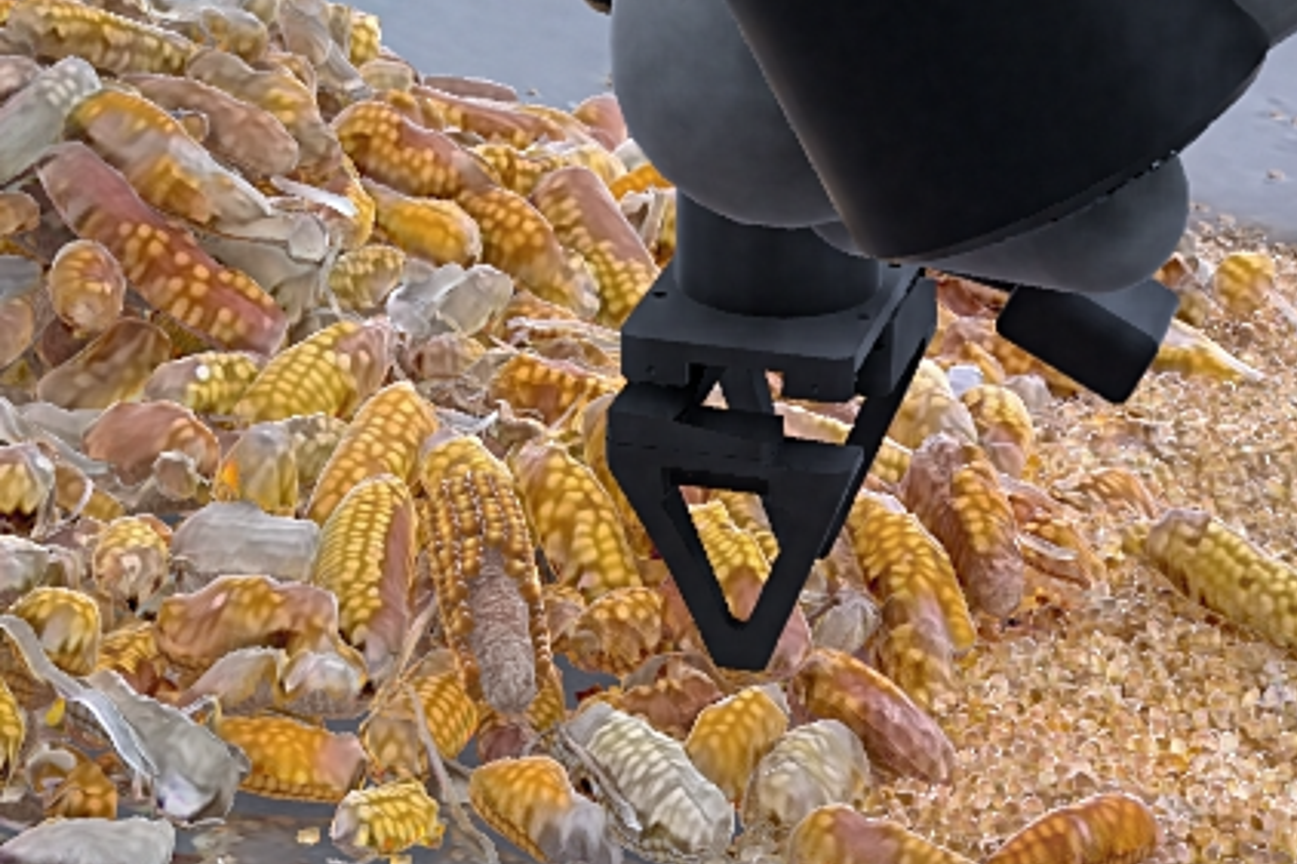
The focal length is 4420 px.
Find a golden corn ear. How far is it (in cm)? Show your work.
Pixel: (573, 490)
Endpoints: (534, 531), (614, 503)
Size in the image = √((614 - 534)² + (531 - 503)²) = 85 px
True size ≈ 3.2 cm
Distance from the camera = focal length × true size / size in the image = 4420 × 3.2 / 85 = 166.4 cm
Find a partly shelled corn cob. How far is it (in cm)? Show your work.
Pixel: (502, 567)
Endpoints: (437, 604), (537, 583)
Size in the image = √((537 - 437)² + (604 - 583)²) = 102 px
True size ≈ 3.7 cm
Distance from the camera = focal length × true size / size in the image = 4420 × 3.7 / 102 = 160.3 cm
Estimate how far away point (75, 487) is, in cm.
173.0
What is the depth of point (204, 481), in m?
1.721
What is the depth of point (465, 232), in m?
1.912
